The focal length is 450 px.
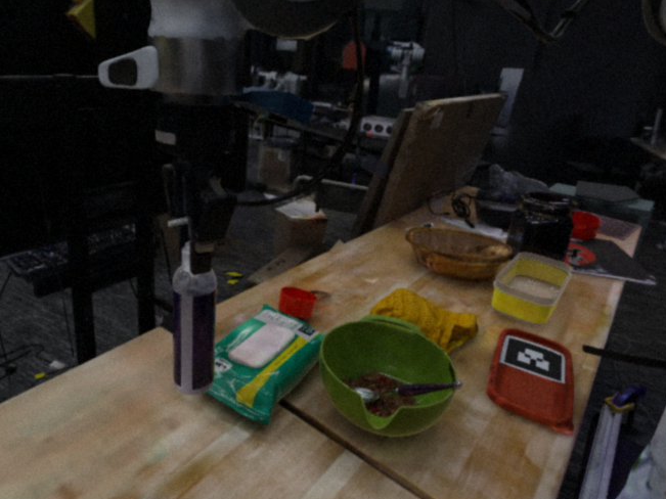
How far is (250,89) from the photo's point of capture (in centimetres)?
43.6

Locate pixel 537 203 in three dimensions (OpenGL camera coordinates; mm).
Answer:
(493, 121, -1216)

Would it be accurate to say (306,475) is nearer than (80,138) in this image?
Yes

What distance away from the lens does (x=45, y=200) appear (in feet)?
4.12

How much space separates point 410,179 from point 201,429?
1.05 meters

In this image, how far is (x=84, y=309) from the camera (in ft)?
4.79

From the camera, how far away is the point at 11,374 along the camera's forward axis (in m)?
1.89

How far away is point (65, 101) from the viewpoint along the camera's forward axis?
3.889 ft

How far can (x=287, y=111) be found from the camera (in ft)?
1.36

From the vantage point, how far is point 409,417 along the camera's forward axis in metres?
0.60

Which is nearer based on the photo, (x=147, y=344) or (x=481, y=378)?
(x=147, y=344)

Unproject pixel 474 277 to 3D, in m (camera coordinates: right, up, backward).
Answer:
(0.315, -0.058, -1.128)

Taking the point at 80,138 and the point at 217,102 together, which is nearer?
the point at 217,102

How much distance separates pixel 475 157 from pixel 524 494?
1.61 metres

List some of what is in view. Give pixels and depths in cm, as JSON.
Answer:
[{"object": "red tray", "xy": [526, 388], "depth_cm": 80.7}, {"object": "green bowl", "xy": [352, 359], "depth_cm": 75.5}, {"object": "brown wicker basket", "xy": [471, 250], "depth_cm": 122.2}, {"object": "purple pump bottle", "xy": [201, 367], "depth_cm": 50.7}]

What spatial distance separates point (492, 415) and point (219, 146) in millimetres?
579

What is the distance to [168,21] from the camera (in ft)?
1.14

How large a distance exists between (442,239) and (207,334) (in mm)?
866
